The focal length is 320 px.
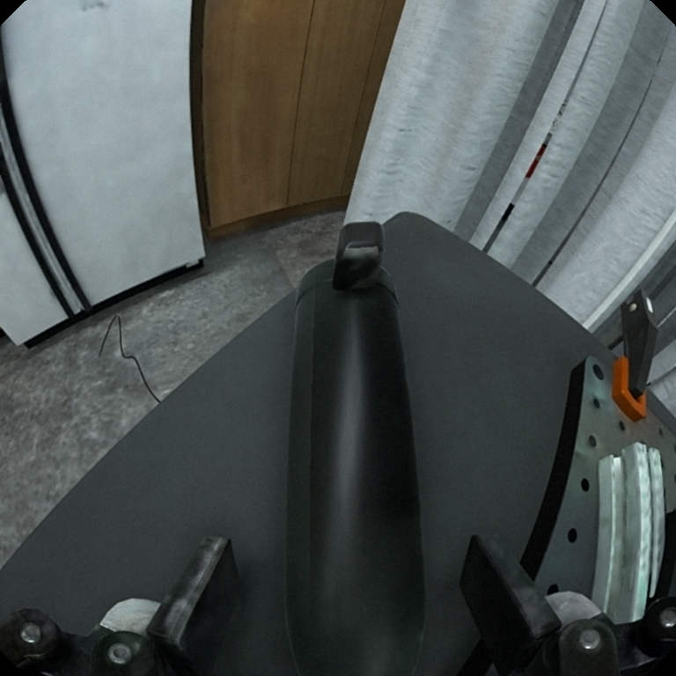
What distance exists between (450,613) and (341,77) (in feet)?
4.600

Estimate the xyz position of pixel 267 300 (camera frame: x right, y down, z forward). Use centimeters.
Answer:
(-26.6, -14.1, 116.6)

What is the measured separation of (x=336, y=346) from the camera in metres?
0.092

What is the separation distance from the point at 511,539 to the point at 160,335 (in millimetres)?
1147

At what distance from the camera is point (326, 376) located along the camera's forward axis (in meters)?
0.087

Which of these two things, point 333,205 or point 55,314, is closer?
point 55,314

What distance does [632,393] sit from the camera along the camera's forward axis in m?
0.128

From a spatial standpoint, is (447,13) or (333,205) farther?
(333,205)

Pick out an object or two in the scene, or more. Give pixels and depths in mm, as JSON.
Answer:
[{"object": "black cylinder", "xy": [336, 503], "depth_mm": 67}, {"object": "brown wooden panel", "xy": [240, 121], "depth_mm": 890}]

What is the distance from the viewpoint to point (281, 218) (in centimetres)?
145.2

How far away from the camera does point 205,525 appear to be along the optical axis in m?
0.087

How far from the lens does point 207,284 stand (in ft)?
3.822

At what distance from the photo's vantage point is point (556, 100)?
0.283m

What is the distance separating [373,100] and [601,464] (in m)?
1.479

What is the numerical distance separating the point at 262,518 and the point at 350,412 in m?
0.052

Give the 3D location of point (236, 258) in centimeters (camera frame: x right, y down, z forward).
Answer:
(-43.2, -33.8, 127.1)

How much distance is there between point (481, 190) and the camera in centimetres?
54.4

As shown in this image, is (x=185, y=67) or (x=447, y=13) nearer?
(x=447, y=13)
